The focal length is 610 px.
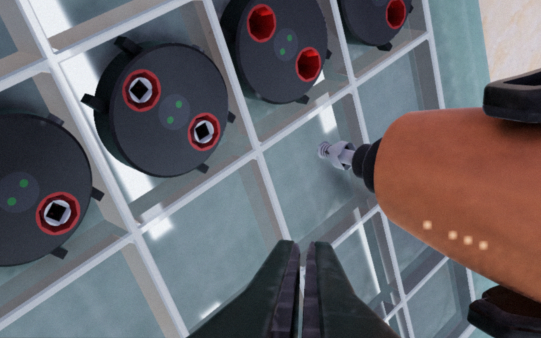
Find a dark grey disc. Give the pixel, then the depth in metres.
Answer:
(275, 63), 0.224 metres

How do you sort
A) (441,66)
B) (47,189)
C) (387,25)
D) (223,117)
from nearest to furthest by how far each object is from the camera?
(47,189) < (223,117) < (387,25) < (441,66)

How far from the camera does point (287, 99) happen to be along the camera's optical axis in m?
0.231

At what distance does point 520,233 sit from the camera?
0.376ft

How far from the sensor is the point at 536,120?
110 millimetres

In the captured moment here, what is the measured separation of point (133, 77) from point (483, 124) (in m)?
0.112

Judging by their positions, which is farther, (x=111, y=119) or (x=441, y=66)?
(x=441, y=66)

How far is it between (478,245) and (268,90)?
4.65 inches

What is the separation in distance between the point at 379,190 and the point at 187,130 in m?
0.082

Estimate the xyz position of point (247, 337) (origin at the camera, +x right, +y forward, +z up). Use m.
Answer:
(-0.003, 0.087, -0.024)

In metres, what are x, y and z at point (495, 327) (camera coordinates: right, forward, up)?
(0.046, 0.122, -0.032)

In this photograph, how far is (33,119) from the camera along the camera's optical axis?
173mm

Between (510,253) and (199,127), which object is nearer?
(510,253)

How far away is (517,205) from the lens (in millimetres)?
114

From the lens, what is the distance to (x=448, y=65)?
0.319 m

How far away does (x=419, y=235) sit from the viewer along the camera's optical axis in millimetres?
142

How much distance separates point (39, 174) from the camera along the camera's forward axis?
0.581 ft
